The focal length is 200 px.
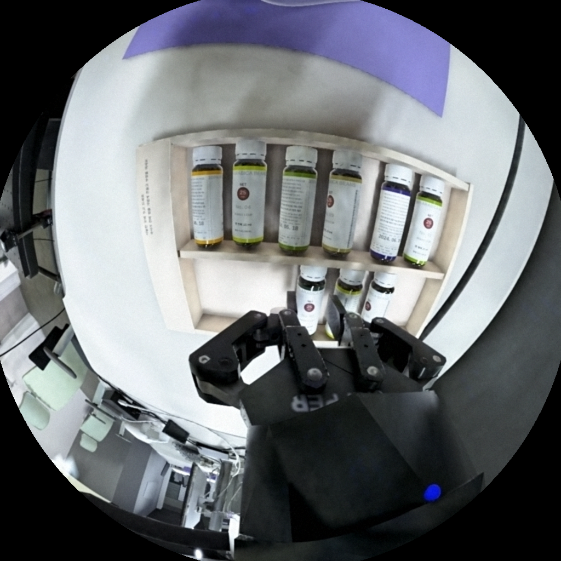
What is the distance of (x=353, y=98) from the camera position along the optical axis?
106 millimetres

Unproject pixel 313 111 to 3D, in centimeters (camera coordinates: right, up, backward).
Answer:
(2.6, 13.0, -11.5)

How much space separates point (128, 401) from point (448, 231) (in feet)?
2.669

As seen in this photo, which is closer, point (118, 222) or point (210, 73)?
point (210, 73)

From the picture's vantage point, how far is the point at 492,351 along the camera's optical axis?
193 mm

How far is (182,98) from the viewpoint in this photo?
107 millimetres

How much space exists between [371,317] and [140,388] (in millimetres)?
503

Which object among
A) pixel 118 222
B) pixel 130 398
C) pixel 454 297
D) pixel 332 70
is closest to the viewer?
pixel 332 70

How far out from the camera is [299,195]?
4.94 inches

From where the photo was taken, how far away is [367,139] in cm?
12.3

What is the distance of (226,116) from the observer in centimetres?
11.9

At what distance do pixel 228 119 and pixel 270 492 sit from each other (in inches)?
8.00

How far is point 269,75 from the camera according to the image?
0.099 meters

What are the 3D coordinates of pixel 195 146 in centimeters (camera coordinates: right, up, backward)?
(-6.9, 10.9, -12.8)

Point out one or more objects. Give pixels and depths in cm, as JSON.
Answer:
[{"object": "white-labeled bottle", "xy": [398, 199], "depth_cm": 12.1}]

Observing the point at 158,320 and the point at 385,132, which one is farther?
the point at 158,320

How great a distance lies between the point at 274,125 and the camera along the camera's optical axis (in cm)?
12.3

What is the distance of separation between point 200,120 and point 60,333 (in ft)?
5.182
